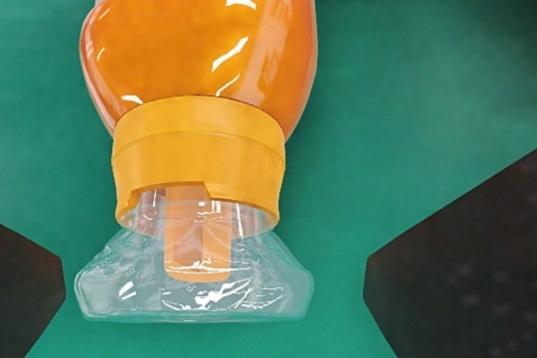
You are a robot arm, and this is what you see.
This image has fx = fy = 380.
What's the depth to the clear cap located at (200, 256)?
The clear cap located at (200, 256) sits about 3.3 in away.

Determine the physical width of the clear cap located at (200, 256).
I'd estimate 2.1 in.

